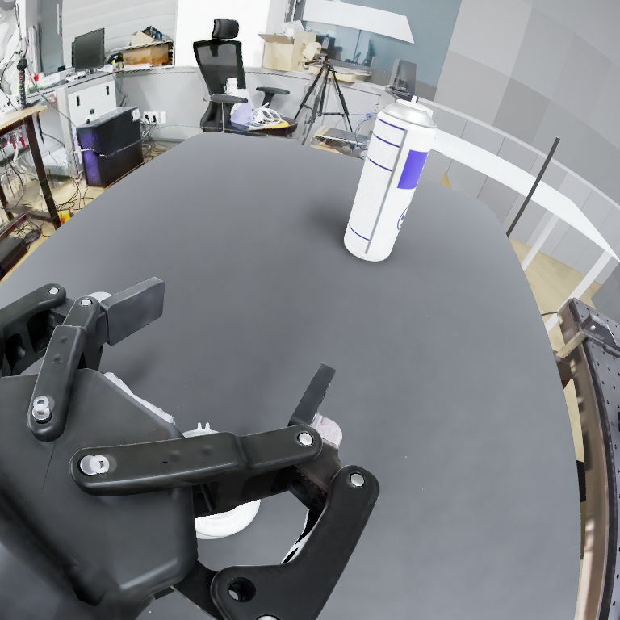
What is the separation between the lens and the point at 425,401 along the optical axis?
239mm

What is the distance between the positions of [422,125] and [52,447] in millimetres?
314

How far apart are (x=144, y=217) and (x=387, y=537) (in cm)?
42.6

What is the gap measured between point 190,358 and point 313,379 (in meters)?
0.154

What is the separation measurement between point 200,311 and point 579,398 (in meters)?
0.468

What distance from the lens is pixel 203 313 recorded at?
264 mm

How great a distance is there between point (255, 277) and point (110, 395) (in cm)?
23.6

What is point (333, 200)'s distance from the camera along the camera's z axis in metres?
0.437

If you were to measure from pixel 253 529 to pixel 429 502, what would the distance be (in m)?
0.126

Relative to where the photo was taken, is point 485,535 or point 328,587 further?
point 485,535

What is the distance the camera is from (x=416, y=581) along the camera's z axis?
14.0 centimetres

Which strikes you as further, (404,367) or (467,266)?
(467,266)

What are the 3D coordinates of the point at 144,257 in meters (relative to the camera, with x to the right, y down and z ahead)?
(-0.182, -0.058, 0.300)

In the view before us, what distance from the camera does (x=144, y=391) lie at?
0.206 meters

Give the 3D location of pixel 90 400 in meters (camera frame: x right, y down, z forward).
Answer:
(-0.064, 0.026, 0.071)

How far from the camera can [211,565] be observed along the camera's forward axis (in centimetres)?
13.6

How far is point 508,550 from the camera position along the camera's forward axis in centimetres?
15.2

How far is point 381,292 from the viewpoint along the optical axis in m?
0.318

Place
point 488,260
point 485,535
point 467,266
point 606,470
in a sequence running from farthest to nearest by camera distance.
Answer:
point 488,260 → point 467,266 → point 606,470 → point 485,535

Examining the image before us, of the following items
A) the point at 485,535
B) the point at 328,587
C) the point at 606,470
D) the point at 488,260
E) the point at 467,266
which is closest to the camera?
the point at 328,587

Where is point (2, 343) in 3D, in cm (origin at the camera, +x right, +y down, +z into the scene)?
(-11.0, 1.2, 6.9)

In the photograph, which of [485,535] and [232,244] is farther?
[232,244]

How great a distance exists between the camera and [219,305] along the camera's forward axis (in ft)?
0.895
